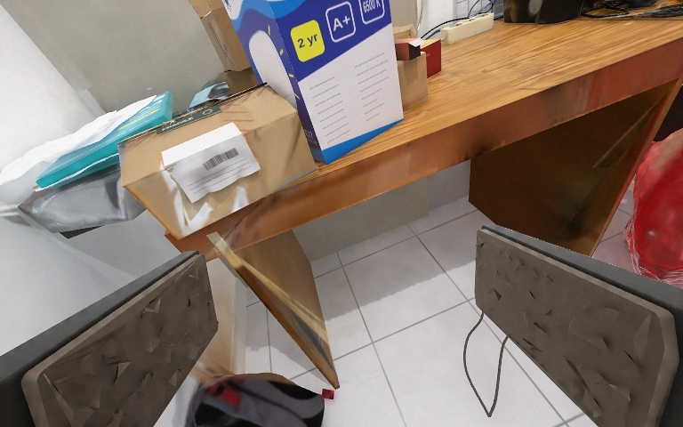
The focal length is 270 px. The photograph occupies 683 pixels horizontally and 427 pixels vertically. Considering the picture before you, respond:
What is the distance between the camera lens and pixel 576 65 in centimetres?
48.3

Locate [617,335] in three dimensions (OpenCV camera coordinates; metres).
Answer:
(0.042, 0.019, 0.040)

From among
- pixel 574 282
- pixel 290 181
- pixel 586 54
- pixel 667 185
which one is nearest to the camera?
pixel 574 282

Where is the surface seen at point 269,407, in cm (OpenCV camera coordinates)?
(-20.6, 56.0, 76.6)

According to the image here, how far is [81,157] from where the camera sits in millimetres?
469

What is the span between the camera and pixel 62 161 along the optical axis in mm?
485

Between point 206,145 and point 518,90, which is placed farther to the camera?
point 518,90

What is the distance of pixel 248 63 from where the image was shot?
0.564 metres

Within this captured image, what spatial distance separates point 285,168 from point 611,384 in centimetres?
40.2

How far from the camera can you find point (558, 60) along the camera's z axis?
519 mm

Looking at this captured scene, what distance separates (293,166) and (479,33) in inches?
31.84

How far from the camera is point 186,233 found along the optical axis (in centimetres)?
39.1

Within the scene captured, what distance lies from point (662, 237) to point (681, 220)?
0.061 metres

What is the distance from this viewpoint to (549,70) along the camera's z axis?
19.54 inches

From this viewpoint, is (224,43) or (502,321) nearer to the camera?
(502,321)

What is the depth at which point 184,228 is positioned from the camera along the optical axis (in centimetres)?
38.5
